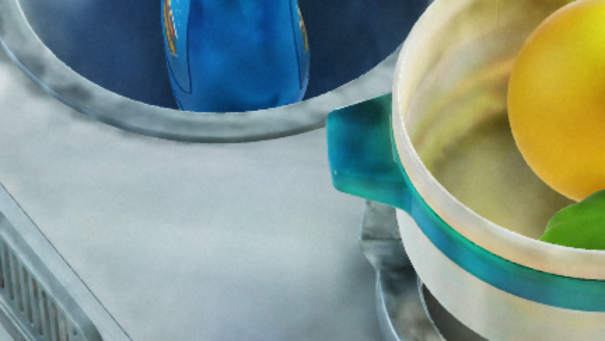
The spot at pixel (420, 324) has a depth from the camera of 1.11 m.
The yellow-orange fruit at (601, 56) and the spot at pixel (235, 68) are 0.18 m apart.
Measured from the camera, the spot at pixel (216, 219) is 1.15 m away.
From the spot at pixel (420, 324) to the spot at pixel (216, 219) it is 0.08 m.
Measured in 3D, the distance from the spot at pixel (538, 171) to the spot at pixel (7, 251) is 0.20 m.
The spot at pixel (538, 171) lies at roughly 1.10 m from the camera.
